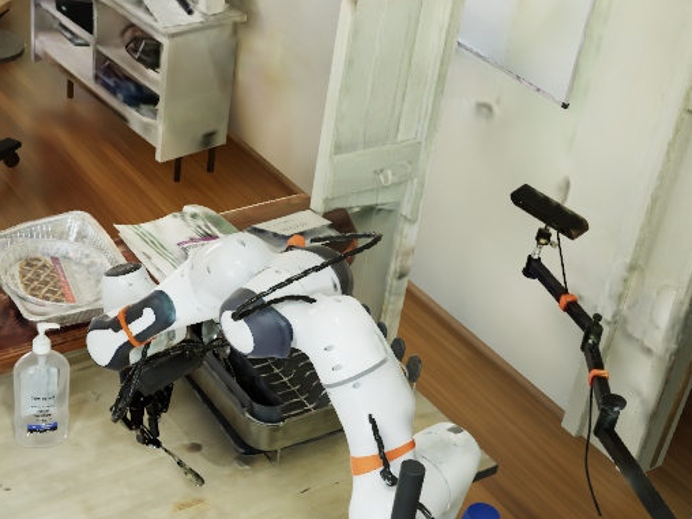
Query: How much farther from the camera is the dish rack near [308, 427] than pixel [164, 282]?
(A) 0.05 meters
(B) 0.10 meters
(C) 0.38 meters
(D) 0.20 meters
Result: C
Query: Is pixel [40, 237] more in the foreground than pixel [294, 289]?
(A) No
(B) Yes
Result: A
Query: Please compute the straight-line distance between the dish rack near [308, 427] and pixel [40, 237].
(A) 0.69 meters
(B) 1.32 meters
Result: A
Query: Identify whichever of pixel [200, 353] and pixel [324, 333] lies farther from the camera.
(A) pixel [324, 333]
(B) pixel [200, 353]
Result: B
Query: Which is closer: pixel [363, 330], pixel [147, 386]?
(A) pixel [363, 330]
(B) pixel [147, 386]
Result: A
